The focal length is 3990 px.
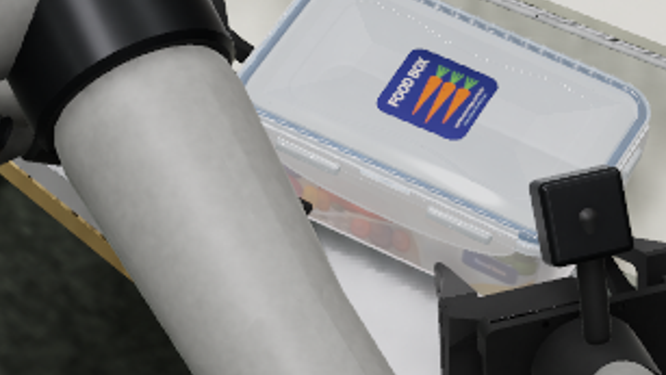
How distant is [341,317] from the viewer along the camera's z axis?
5.089 feet

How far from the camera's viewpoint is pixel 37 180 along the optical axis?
213.8 cm

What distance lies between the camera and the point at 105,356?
9.167 ft

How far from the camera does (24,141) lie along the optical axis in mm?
2011

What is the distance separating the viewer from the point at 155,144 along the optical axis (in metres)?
1.55

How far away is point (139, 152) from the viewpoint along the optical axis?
1555 millimetres

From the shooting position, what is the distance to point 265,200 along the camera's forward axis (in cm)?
155.6

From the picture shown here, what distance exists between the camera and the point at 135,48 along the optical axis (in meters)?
1.56
